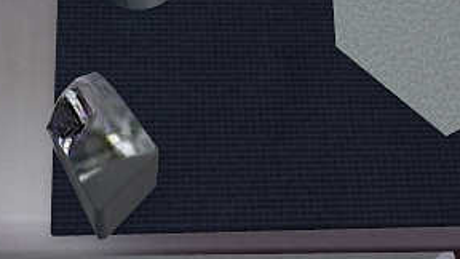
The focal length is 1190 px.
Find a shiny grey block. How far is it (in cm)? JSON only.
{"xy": [90, 139], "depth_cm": 112.4}
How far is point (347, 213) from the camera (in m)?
1.18
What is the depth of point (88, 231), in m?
1.14
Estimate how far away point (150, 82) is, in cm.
122.9
